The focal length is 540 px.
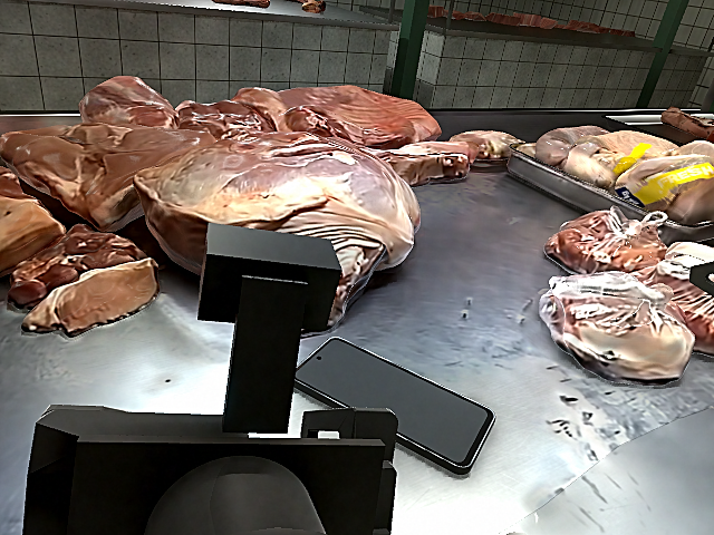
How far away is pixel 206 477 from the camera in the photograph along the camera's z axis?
6.56 inches

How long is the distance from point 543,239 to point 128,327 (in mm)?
592

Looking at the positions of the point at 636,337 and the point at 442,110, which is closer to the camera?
the point at 636,337

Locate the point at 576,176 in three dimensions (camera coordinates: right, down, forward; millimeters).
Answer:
(393, -163, 959)

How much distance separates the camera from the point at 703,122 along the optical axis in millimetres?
1609

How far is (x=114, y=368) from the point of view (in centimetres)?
45.3

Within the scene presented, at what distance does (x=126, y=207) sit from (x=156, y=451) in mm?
508

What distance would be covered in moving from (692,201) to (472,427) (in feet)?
1.817

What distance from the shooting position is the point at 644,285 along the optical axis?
1.660 ft

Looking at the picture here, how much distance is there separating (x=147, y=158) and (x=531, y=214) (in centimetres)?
59.6

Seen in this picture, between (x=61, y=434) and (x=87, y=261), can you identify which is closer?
(x=61, y=434)

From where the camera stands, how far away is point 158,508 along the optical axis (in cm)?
16.7

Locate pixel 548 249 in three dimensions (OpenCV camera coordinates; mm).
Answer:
(265, -26, 742)

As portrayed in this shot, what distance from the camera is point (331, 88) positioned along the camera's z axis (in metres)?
1.144

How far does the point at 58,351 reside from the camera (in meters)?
0.462

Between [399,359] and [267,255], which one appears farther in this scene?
[399,359]

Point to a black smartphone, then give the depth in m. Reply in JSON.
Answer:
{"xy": [438, 420], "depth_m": 0.437}

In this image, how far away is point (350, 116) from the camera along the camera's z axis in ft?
3.530
